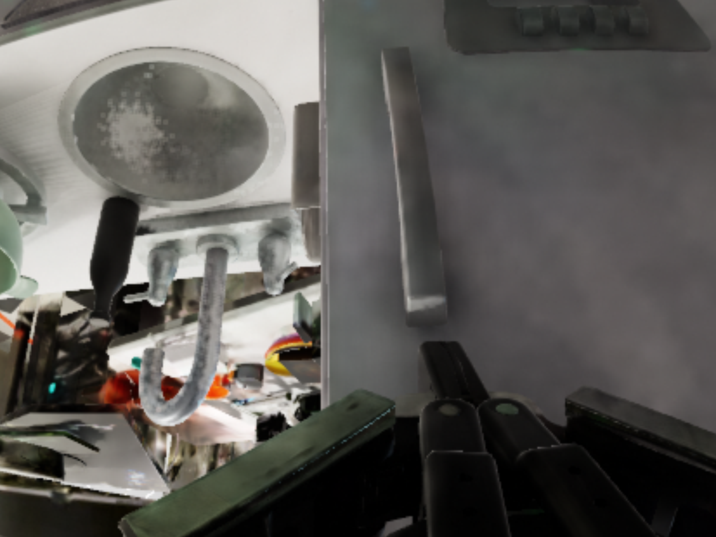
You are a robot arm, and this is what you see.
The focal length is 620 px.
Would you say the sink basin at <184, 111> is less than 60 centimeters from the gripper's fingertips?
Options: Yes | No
Yes

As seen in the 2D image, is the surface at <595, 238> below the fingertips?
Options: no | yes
no

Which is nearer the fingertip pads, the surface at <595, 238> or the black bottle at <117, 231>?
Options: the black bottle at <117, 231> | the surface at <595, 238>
the surface at <595, 238>

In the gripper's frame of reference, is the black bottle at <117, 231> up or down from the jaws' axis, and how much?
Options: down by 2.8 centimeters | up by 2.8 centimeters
down by 2.8 centimeters

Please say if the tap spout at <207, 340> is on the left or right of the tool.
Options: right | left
left

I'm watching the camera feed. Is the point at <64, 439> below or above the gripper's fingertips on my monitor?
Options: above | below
below

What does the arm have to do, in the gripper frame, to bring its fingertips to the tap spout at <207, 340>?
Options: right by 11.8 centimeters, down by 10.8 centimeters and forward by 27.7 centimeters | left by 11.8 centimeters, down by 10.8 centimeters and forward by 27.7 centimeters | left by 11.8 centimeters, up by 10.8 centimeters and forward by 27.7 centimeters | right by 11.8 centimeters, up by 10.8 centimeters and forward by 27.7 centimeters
left by 11.8 centimeters, down by 10.8 centimeters and forward by 27.7 centimeters

